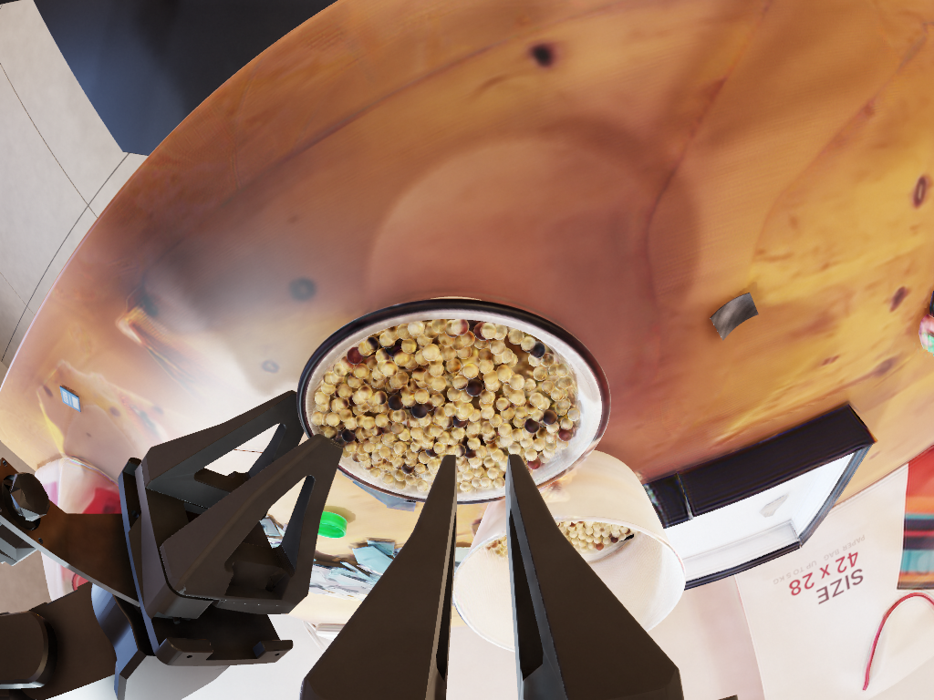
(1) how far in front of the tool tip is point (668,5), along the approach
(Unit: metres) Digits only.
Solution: 0.065
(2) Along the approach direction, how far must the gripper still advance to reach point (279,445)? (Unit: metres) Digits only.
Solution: 0.032
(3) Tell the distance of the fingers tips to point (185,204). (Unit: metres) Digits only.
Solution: 0.147
